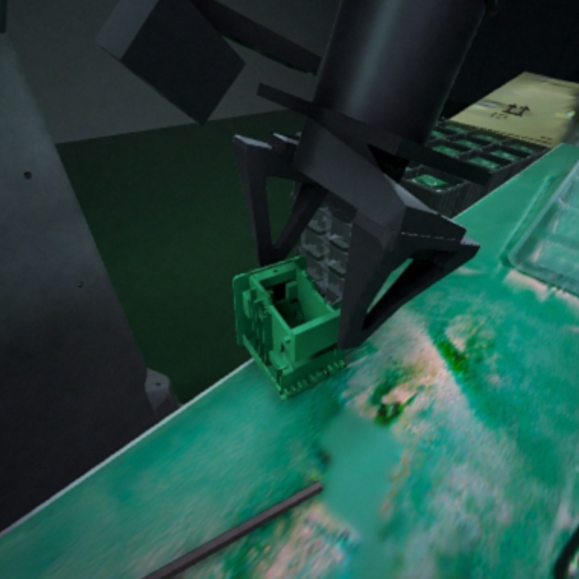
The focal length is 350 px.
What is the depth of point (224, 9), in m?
0.099
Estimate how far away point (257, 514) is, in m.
0.157
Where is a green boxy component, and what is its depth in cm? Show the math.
Position in the image: (294, 325)
Opposite edges: (257, 268), (319, 382)
Size in pixels = √((319 − 257)² + (382 − 268)²) = 130 px
Real size ≈ 8.0 cm
Depth = focal length × real size ÷ size in pixels = 350 × 8.0 ÷ 130 = 21.5 cm
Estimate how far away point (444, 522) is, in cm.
16.4
